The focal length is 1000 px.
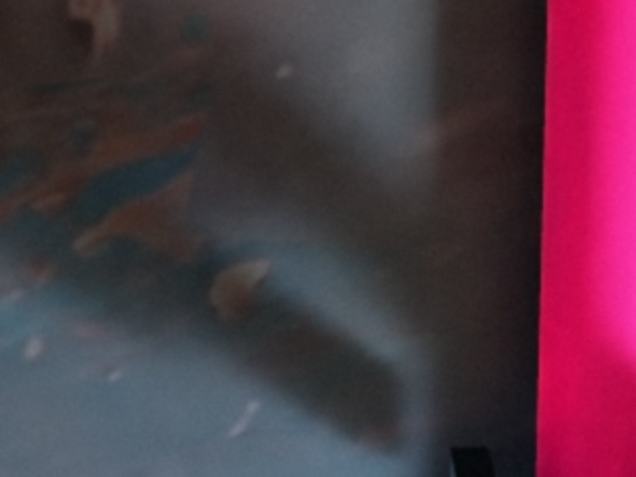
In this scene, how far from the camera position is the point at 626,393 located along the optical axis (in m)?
0.18

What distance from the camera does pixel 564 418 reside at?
18.8cm

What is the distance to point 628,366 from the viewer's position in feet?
0.59

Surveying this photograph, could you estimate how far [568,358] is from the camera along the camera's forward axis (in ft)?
0.61

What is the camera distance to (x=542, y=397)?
194 millimetres

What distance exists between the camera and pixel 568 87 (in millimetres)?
177
